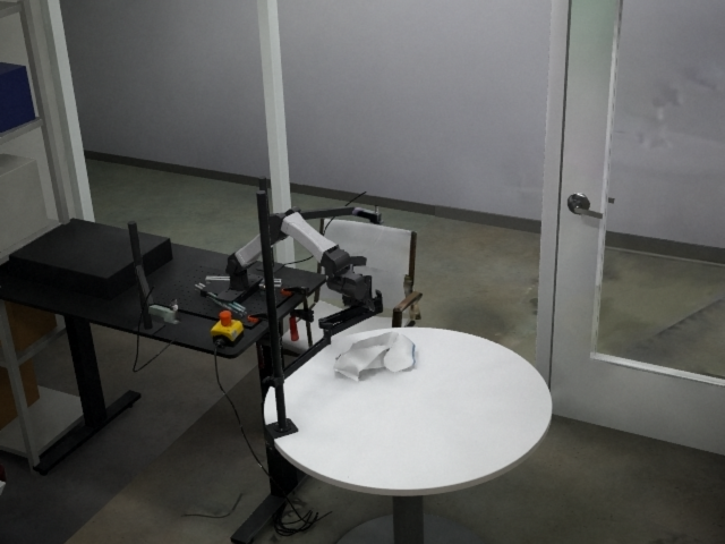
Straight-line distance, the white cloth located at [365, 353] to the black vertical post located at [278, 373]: 0.42 meters.
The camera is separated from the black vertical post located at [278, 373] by 3.06 meters.
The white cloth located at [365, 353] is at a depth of 3.39 meters.
